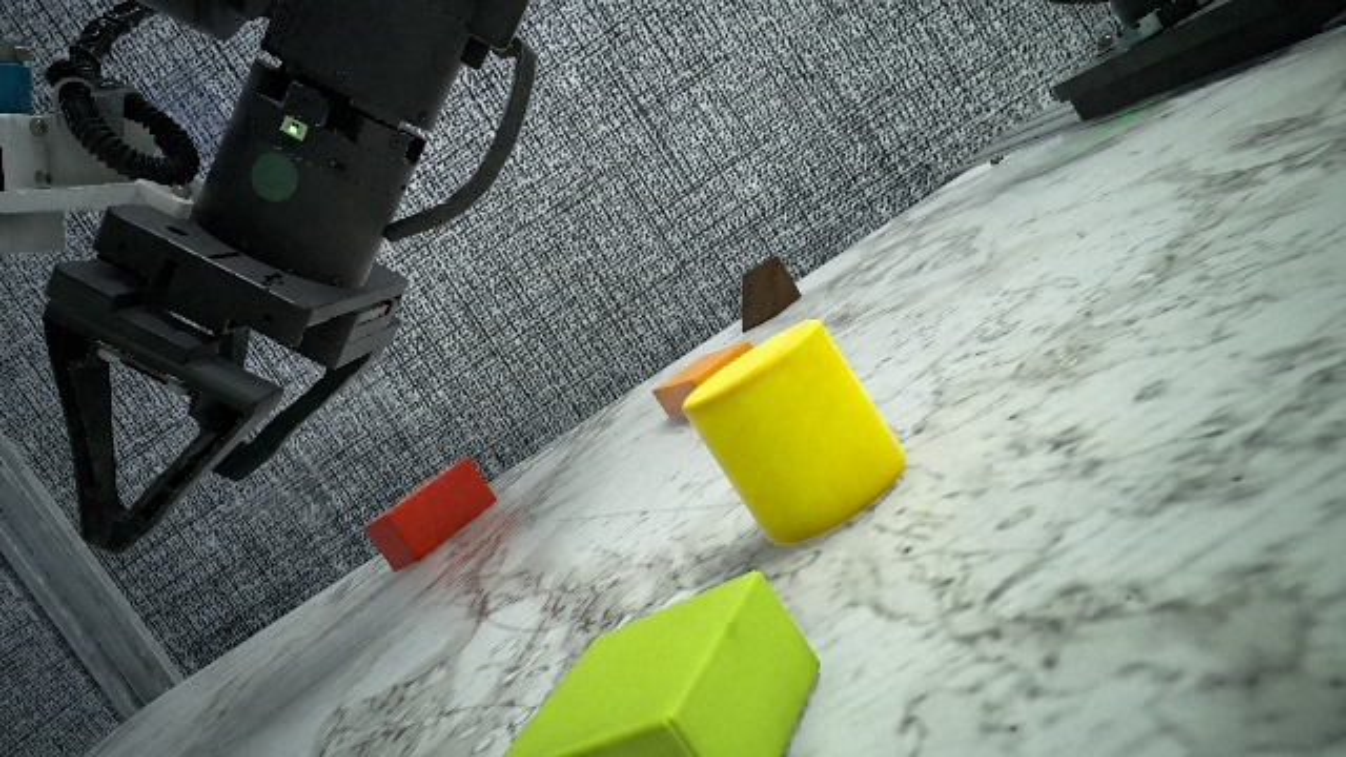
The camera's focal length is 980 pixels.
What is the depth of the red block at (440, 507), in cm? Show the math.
True size ≈ 6.5 cm
Edges: (380, 551), (483, 478)
Apparent size = √((483 − 380)² + (551 − 478)²) = 126 px
Depth = focal length × true size ÷ apparent size = 980 × 6.5 ÷ 126 = 50.6 cm
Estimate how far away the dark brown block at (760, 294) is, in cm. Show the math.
True size ≈ 3.2 cm
Edges: (742, 305), (790, 277)
Apparent size = √((790 − 742)² + (305 − 277)²) = 56 px
Depth = focal length × true size ÷ apparent size = 980 × 3.2 ÷ 56 = 56.0 cm
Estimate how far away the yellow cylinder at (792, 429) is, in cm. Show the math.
True size ≈ 3.6 cm
Edges: (744, 355), (851, 519)
Apparent size = √((851 − 744)² + (519 − 355)²) = 196 px
Depth = focal length × true size ÷ apparent size = 980 × 3.6 ÷ 196 = 18.0 cm
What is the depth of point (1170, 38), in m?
0.402
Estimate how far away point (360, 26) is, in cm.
28.6
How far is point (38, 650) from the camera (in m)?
0.720
